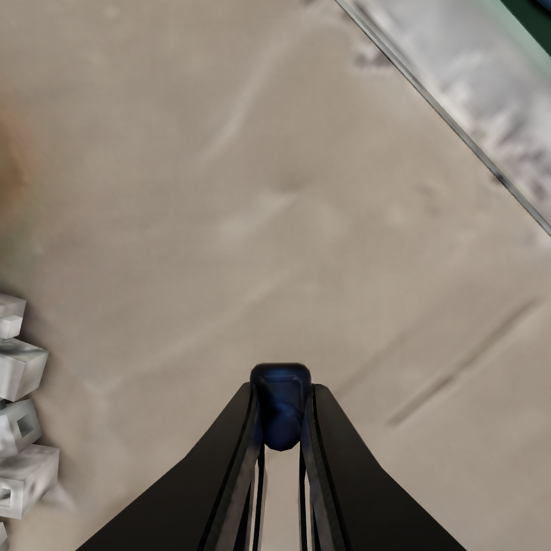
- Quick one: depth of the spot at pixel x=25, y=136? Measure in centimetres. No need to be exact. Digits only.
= 16
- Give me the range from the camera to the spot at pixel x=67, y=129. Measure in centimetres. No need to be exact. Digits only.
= 16
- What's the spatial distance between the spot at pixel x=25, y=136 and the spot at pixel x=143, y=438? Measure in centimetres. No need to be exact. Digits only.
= 13
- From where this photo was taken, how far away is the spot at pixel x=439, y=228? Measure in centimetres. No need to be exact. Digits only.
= 16
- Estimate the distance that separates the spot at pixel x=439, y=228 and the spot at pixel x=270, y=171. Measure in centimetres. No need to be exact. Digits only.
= 7
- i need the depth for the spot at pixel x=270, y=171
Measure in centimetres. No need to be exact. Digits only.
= 16
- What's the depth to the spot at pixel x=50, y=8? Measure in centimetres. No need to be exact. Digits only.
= 16
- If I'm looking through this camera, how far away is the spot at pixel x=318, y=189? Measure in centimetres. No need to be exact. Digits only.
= 16
